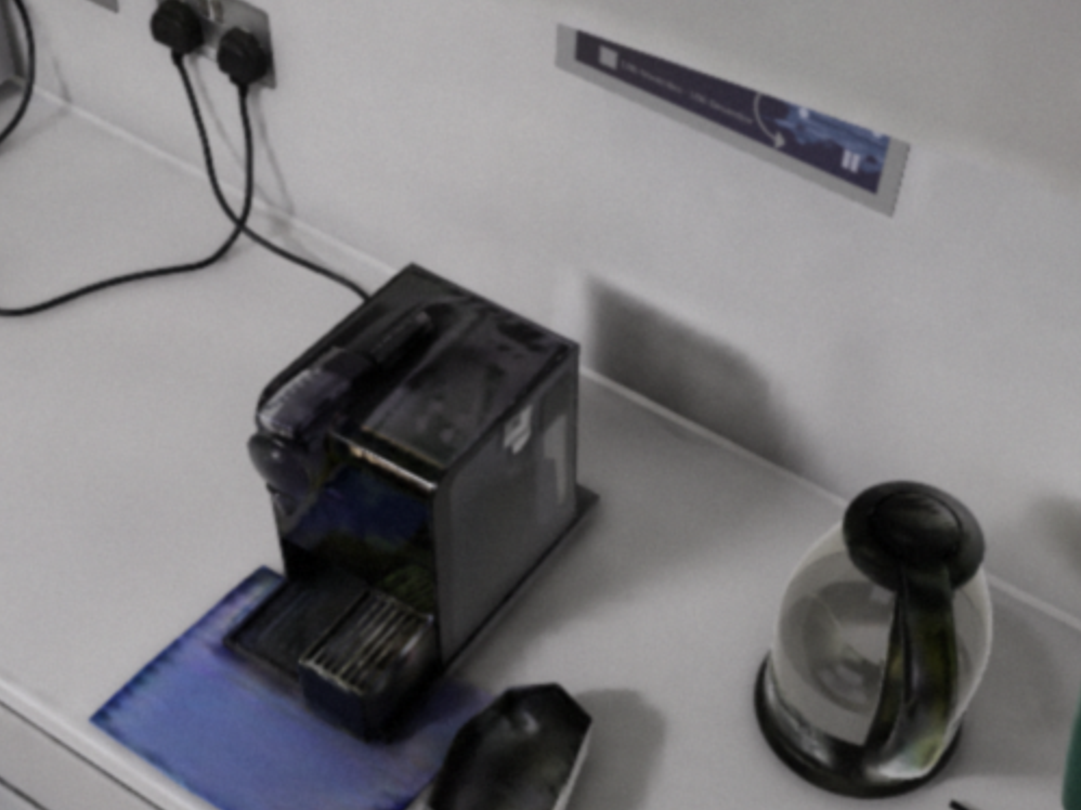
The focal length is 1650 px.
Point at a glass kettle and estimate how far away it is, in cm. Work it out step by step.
Position in the image: (867, 642)
Edge pixels: (780, 605), (983, 673)
Size in the image = sqrt((983 - 780)^2 + (673 - 605)^2) = 214 px
True size: about 16.2 cm
Depth = focal length * true size / size in the image = 1650 * 16.2 / 214 = 124.9 cm
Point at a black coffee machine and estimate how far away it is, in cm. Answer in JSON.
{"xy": [453, 475], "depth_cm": 119.9}
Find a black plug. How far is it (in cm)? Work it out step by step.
Position in the image: (248, 53)
Edge pixels: (223, 35), (257, 80)
Size in the image = sqrt((257 - 223)^2 + (80 - 35)^2) = 56 px
True size: about 5.2 cm
Depth = focal length * true size / size in the image = 1650 * 5.2 / 56 = 153.2 cm
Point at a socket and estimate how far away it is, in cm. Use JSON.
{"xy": [239, 16], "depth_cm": 155.6}
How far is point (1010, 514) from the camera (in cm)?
141.7
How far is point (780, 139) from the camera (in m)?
1.29
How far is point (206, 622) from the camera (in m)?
1.38
